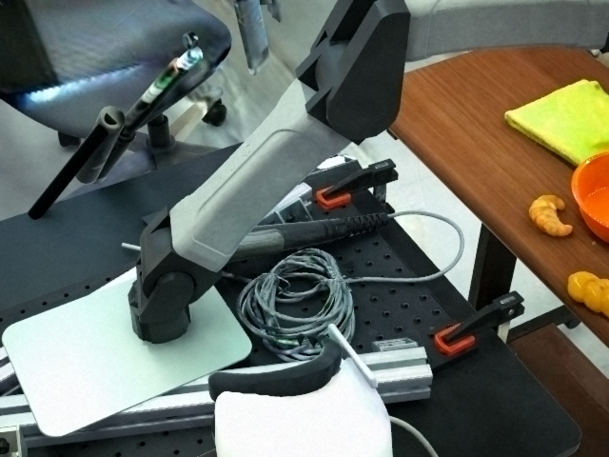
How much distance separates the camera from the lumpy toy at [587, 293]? 103.7 centimetres
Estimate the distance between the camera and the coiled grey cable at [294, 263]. 108.8 centimetres
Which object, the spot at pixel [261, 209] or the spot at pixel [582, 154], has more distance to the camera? the spot at pixel [582, 154]
